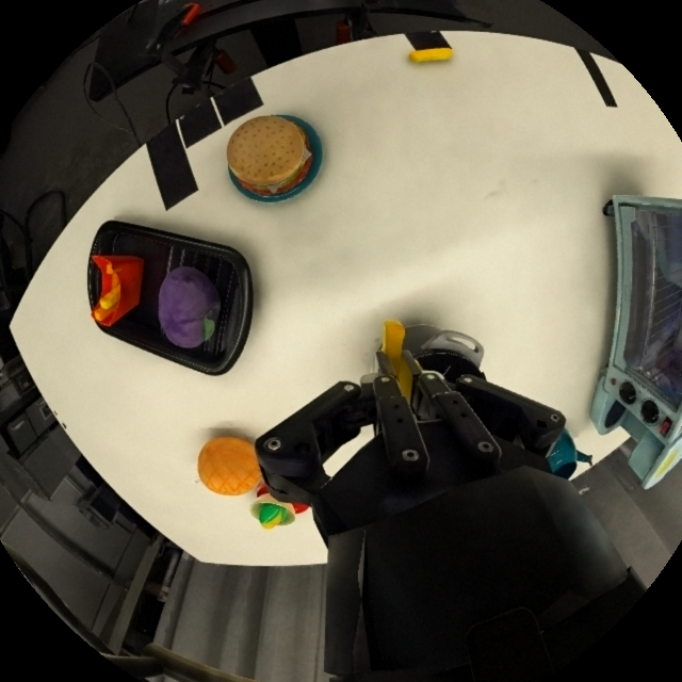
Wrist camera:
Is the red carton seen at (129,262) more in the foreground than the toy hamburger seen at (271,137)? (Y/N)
N.
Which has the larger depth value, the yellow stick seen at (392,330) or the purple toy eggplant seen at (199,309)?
purple toy eggplant
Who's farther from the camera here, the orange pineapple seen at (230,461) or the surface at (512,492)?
orange pineapple seen at (230,461)
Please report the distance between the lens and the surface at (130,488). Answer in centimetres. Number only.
46.7
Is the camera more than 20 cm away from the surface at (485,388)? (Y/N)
N.
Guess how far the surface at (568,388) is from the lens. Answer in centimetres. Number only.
34.3
